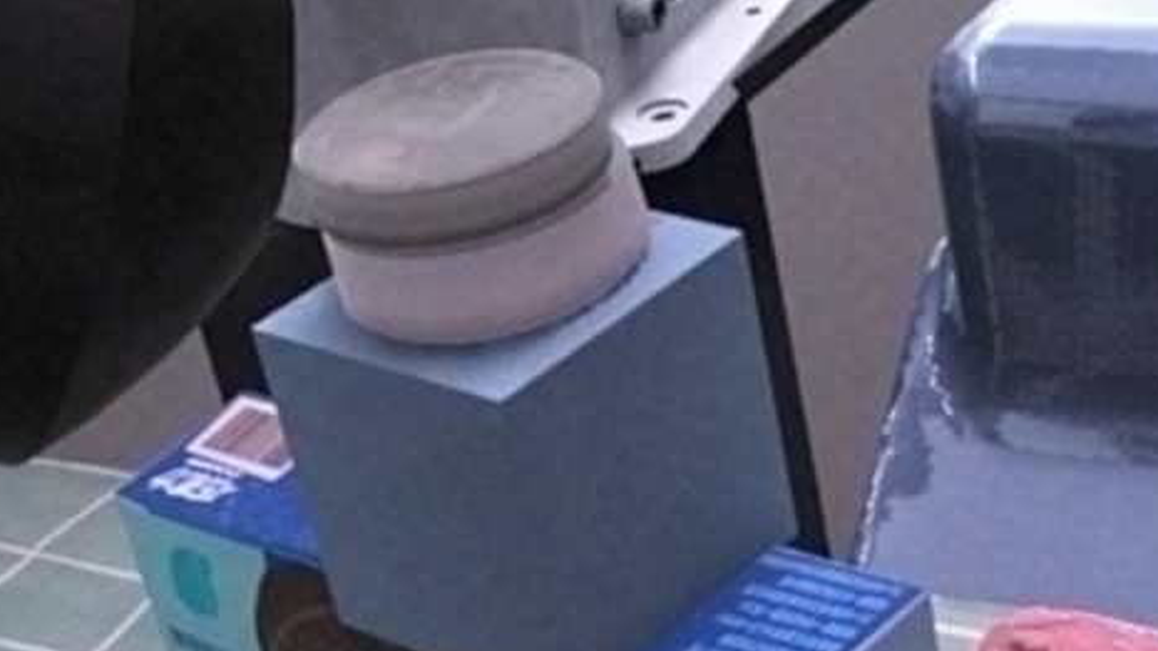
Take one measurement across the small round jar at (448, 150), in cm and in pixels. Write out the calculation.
Physical span ≈ 6.0 cm
Opposite edges: (300, 183), (608, 115)
Apparent span = sqrt((608 - 300)^2 + (183 - 115)^2) = 315 px
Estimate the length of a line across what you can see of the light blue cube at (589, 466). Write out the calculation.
Physical span ≈ 9.9 cm
Opposite edges: (311, 524), (777, 428)
Apparent span = sqrt((777 - 311)^2 + (524 - 428)^2) = 476 px
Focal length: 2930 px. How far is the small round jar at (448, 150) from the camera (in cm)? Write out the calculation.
Depth = focal length * physical span / apparent span = 2930 * 6.0 / 315 = 55.8 cm
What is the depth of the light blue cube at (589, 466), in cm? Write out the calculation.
Depth = focal length * physical span / apparent span = 2930 * 9.9 / 476 = 60.9 cm
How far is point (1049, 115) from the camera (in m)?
0.883
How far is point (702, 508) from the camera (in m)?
0.594
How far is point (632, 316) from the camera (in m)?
0.563
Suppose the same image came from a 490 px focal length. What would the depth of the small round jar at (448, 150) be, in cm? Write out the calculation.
Depth = focal length * physical span / apparent span = 490 * 6.0 / 315 = 9.3 cm
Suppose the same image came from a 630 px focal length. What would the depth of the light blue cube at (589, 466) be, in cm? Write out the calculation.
Depth = focal length * physical span / apparent span = 630 * 9.9 / 476 = 13.1 cm
